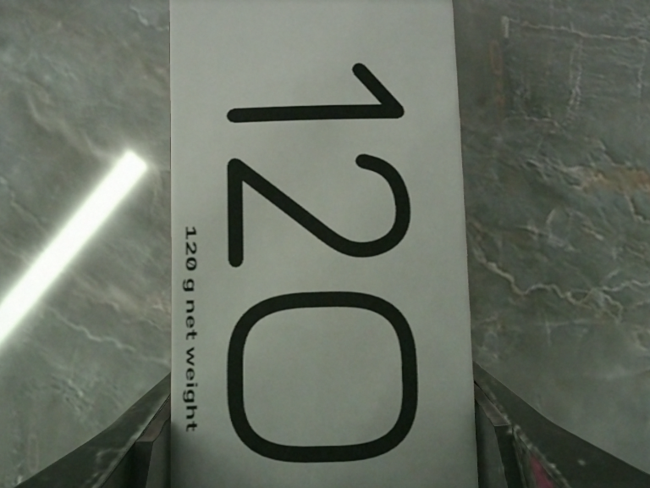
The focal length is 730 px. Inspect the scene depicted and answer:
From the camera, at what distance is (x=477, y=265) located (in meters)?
0.215

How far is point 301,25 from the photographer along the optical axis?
0.386 feet

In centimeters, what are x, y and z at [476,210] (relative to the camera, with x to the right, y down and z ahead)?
(4.5, -1.0, 21.7)

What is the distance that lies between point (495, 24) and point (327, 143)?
0.436ft

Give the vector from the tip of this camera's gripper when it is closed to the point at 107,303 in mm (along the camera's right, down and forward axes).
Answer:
(-64, -2, 80)

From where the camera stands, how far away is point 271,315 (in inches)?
4.40

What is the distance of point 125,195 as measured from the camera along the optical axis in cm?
22.2

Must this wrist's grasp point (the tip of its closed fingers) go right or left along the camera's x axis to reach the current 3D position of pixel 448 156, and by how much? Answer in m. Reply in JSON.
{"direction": "right", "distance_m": 0.020}

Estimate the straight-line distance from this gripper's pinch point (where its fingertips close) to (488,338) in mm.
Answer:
89

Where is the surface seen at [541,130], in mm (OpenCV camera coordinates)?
(65, -34, 220)

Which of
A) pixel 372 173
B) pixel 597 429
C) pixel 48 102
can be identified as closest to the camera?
pixel 372 173

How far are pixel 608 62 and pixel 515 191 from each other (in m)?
0.050

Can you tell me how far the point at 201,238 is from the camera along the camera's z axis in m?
0.113

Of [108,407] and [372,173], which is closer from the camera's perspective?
[372,173]

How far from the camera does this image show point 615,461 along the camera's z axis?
8.6 cm

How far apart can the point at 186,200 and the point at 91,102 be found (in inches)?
5.08

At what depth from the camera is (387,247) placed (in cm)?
11.3

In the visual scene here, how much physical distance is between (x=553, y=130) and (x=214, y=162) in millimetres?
138

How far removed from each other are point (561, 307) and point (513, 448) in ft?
0.405

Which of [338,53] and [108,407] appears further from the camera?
[108,407]

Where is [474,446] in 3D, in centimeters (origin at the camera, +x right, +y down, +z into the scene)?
(2.2, 3.0, 10.9)

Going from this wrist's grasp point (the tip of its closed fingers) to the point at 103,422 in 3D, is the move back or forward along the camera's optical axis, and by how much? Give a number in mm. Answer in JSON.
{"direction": "forward", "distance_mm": 75}

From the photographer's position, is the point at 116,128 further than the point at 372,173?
Yes

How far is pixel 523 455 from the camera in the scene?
93mm

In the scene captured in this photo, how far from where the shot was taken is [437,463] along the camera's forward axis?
10.9cm

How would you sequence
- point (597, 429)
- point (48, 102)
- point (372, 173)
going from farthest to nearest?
point (48, 102) → point (597, 429) → point (372, 173)

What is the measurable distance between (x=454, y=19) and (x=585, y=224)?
0.245 feet
